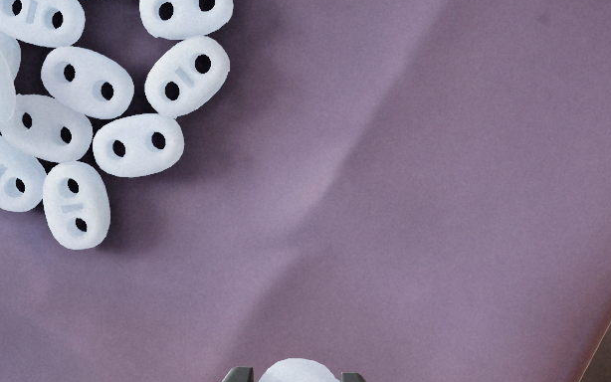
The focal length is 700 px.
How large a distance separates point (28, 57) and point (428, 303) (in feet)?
0.399

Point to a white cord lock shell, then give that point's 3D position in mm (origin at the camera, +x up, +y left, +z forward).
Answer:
(99, 65), at (30, 50, 170)

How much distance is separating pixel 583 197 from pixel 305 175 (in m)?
0.073

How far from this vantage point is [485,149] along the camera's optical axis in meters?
0.181

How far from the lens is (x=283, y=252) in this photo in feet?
0.609

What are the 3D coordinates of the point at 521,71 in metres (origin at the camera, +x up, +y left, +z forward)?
(0.030, -0.055, 0.178)

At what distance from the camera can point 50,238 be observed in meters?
0.185

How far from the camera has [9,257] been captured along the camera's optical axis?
0.186 meters

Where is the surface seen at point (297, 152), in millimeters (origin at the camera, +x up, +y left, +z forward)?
(10, 2, 181)

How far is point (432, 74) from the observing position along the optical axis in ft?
0.584

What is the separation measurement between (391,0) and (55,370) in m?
0.132

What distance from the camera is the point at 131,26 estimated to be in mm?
176

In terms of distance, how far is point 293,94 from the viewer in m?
0.179

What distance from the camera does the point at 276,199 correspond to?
0.183m

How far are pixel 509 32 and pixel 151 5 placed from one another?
3.47 inches
